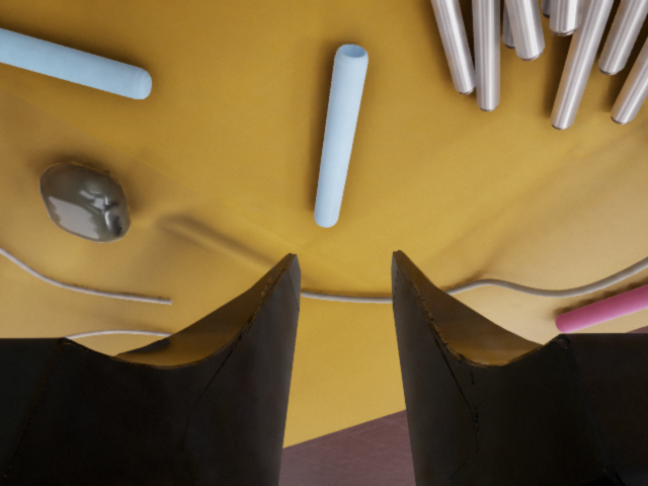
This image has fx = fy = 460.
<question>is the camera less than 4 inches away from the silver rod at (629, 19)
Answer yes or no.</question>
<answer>no</answer>
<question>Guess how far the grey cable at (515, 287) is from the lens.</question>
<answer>10.6 inches</answer>
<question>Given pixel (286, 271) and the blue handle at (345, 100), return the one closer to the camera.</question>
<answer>pixel (286, 271)</answer>
